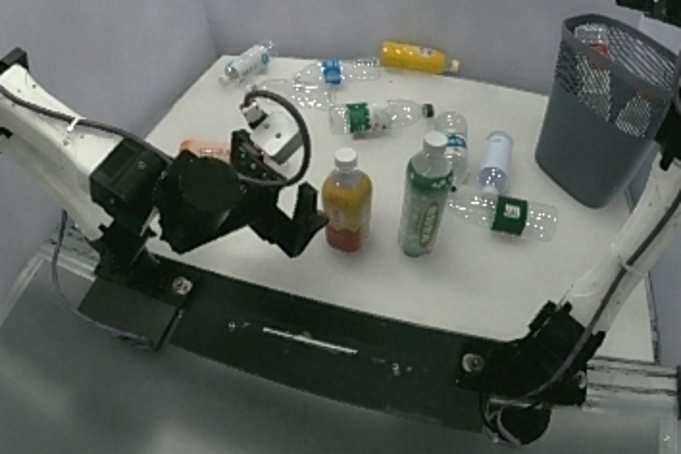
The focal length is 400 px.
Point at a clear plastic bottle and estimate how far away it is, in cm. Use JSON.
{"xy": [327, 74], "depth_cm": 92.5}
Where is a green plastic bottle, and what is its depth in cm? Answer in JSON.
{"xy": [416, 222], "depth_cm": 54.2}
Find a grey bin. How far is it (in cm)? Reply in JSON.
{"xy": [572, 135], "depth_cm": 58.9}
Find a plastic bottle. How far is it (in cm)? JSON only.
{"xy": [353, 233], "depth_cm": 58.8}
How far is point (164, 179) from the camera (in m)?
0.32
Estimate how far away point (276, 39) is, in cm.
110.1
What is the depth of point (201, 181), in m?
0.34
